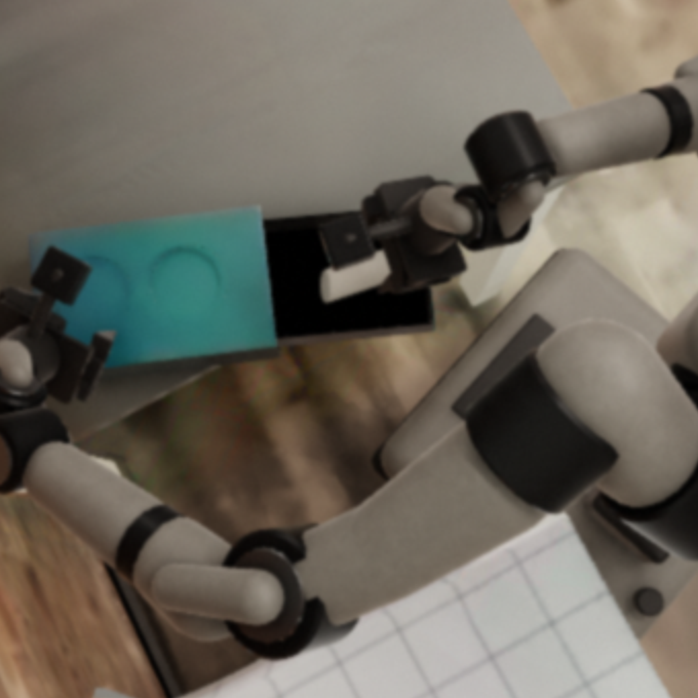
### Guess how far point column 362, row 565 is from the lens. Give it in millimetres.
The depth is 777 mm.

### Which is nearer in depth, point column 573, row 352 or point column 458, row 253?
The closer one is point column 573, row 352.

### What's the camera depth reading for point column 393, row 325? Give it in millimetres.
1273 mm from the camera.

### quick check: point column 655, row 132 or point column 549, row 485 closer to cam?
Point column 549, row 485 is nearer.

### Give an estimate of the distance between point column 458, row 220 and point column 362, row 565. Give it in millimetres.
Around 356 mm, point to point.

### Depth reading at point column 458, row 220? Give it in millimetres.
Around 1015 mm.

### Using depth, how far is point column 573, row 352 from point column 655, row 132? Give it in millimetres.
398 mm or so.

